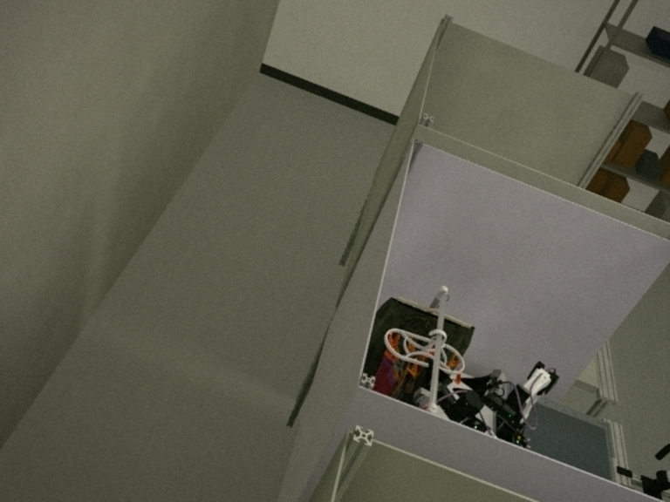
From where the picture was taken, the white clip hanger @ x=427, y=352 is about 252 centimetres away.
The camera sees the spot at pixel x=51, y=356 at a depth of 336 centimetres.
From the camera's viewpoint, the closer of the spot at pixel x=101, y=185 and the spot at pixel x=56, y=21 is the spot at pixel x=56, y=21.
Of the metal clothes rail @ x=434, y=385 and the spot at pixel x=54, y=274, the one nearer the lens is the metal clothes rail @ x=434, y=385.
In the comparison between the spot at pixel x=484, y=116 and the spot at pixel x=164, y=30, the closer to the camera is the spot at pixel x=164, y=30.
